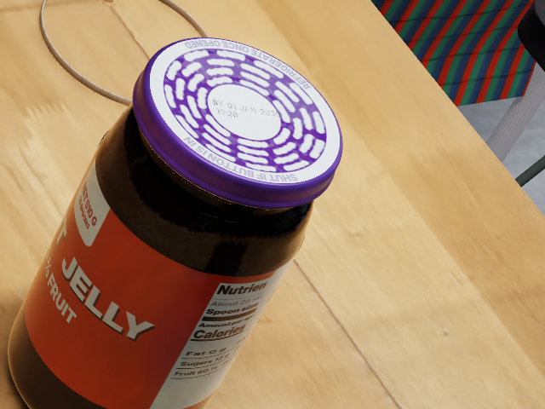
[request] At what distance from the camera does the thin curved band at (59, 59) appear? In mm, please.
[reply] 784mm.
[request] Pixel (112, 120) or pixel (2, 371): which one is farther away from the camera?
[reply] Pixel (112, 120).
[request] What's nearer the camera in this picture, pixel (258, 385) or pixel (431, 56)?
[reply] Pixel (258, 385).
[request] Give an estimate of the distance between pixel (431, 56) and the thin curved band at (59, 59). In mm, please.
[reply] 1318mm.
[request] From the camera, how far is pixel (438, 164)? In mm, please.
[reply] 843mm.
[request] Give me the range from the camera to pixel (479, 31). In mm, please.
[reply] 2090mm.
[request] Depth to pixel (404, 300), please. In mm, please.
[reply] 770mm.
